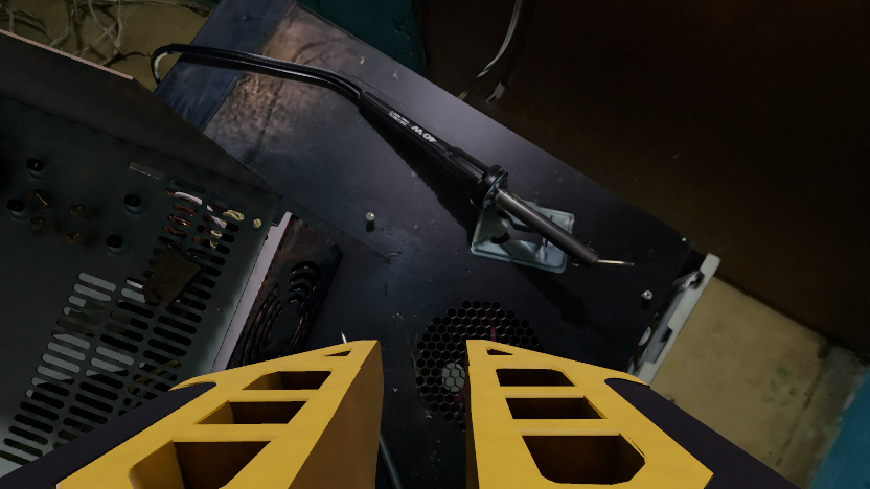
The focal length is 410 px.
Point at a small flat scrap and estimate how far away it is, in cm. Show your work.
Position in the image: (168, 281)
Endpoints: (146, 303), (184, 258)
Span in the image = √((184 - 146)² + (303 - 258)²) = 59 px
Actual span ≈ 2.3 cm
Distance from the camera = focal length × actual span / span in the image = 410 × 2.3 / 59 = 16.0 cm
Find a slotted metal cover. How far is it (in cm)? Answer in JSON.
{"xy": [95, 120], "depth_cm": 15.0}
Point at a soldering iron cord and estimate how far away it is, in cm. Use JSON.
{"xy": [275, 65], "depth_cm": 25.8}
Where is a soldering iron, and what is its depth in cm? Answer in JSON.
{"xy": [479, 180], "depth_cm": 22.5}
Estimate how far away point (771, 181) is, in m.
0.433
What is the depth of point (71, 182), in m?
0.169
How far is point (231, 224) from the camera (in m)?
0.175
